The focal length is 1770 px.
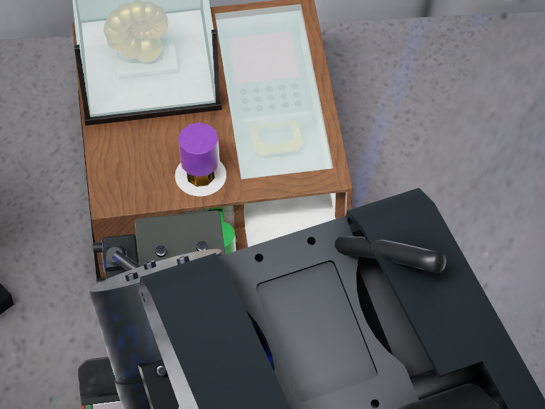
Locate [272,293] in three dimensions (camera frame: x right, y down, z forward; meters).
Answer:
(0.000, 0.025, 0.498)

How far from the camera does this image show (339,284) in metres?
0.501

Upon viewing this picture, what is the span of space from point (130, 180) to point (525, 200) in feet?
0.847

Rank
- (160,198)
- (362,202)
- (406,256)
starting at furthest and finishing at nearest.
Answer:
(362,202) > (160,198) > (406,256)

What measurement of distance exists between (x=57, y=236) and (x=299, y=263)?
2.035ft

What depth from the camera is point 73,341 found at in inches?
41.77

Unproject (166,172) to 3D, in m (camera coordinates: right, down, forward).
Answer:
(-0.062, -0.018, 1.032)

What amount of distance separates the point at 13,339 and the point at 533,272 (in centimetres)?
31.9

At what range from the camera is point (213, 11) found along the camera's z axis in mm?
1103

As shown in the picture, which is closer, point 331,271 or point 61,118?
point 331,271

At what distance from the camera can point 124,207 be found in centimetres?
101.8

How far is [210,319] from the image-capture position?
475 millimetres

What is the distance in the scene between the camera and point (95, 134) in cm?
104.9

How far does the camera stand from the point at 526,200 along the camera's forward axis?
1.117 meters

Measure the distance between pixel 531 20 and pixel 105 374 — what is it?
46.2 centimetres

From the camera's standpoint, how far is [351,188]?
102.5cm
